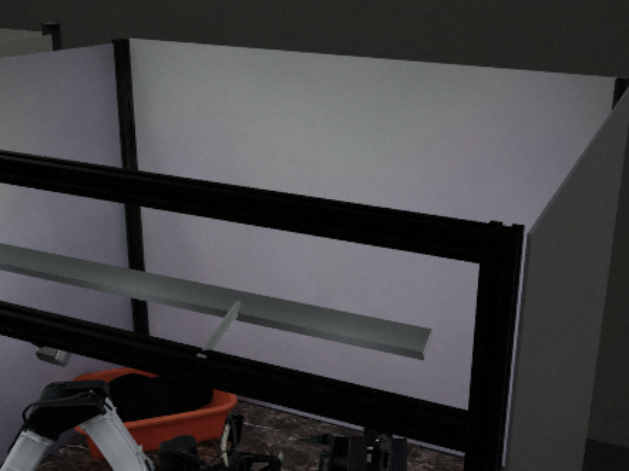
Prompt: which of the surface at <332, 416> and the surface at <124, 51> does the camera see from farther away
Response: That's the surface at <124, 51>.

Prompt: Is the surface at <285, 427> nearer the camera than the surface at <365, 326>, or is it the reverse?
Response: The surface at <365, 326> is nearer.

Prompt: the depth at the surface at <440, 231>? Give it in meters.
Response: It's about 0.72 m away.

